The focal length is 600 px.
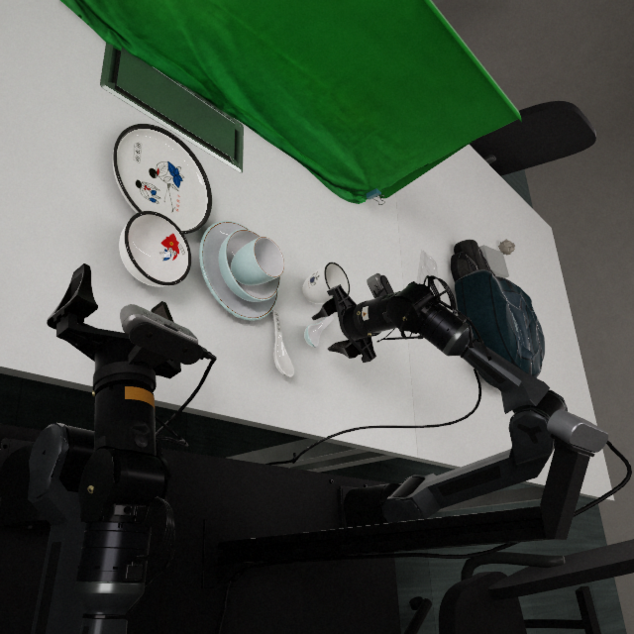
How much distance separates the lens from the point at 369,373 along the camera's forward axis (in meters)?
1.284

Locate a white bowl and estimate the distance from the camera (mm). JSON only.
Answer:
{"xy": [147, 257], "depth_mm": 905}

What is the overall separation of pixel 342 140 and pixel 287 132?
0.121 m

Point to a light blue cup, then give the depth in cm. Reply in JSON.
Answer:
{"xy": [267, 262], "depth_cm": 104.7}

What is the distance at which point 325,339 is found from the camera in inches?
47.29

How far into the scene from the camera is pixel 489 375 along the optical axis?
2.902 feet

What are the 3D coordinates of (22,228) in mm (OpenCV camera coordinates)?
(-376, -113, 771)

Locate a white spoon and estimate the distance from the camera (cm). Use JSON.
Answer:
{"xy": [283, 356], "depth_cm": 107.5}

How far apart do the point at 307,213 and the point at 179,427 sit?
841 mm

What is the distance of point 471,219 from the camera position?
203.9 cm

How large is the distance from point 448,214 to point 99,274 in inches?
51.24

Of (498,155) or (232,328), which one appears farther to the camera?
(498,155)

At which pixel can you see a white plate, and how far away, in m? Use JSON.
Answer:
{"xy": [153, 177], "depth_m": 0.957}

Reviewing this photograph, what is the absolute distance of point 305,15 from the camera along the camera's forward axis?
1.006 m

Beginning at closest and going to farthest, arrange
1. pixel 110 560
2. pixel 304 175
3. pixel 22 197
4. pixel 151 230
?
pixel 110 560 < pixel 22 197 < pixel 151 230 < pixel 304 175

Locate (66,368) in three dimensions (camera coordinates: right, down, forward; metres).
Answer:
(-0.315, 0.064, 0.761)

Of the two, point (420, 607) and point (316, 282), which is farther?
point (420, 607)

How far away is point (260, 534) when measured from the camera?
933mm

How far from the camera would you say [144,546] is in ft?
1.742

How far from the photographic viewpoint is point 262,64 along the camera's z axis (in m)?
1.091

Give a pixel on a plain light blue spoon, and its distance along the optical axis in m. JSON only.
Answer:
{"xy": [317, 329], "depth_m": 1.179}

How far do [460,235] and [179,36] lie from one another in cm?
115.5
